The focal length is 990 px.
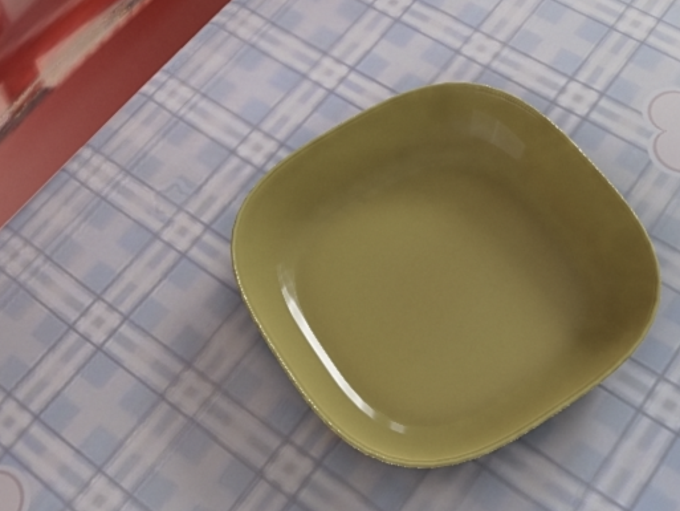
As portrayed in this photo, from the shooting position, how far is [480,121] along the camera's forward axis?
417 mm

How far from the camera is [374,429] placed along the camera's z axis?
1.209ft

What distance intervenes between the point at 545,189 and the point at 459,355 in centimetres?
8.1

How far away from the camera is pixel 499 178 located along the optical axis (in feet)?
1.37

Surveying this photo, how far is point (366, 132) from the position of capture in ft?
1.35

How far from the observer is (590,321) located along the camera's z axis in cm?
38.5

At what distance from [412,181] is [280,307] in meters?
0.08

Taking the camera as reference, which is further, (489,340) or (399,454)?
(489,340)

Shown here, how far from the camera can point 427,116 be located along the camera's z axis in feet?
1.37

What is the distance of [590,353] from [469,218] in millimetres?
76

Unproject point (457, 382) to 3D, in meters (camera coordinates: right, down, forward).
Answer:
(0.045, 0.049, 0.379)

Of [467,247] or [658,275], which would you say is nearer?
[658,275]

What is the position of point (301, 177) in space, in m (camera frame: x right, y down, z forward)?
(-0.016, -0.032, 0.407)

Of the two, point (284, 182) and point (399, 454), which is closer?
point (399, 454)

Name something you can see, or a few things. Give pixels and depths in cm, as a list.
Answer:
- green square dish (477,230): 40.8 cm

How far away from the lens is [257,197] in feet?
1.29

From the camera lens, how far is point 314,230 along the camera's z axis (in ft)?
1.36

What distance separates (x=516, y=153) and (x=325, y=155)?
0.08 meters
